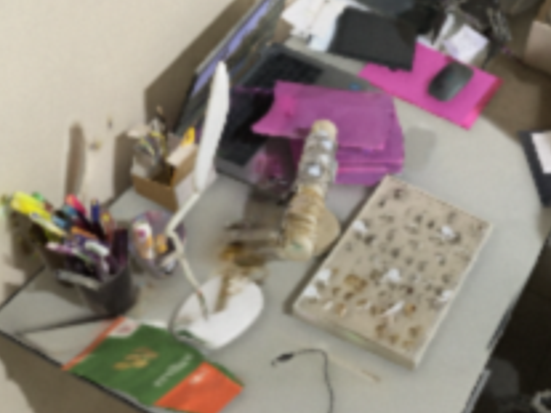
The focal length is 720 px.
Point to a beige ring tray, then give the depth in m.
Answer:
(392, 235), 1.099 m

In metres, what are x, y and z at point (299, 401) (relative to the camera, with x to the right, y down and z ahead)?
(0.038, 0.261, 0.975)

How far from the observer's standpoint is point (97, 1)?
1048 millimetres

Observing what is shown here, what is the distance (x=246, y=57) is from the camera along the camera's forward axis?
130.4 cm

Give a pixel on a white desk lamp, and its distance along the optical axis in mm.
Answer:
(227,299), 1061 mm

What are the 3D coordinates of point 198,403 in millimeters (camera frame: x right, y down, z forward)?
(-92, 257, 973)

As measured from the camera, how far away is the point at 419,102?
131.0 centimetres

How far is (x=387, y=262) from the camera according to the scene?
3.509 feet

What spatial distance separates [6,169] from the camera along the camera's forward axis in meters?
1.029

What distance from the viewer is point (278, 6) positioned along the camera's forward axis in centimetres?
128.8

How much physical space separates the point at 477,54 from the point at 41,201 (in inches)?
32.78

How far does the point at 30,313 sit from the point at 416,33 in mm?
843

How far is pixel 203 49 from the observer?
51.90 inches

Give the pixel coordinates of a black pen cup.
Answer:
(83,267)

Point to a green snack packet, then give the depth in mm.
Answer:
(126, 363), 1004 mm

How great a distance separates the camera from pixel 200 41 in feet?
4.268
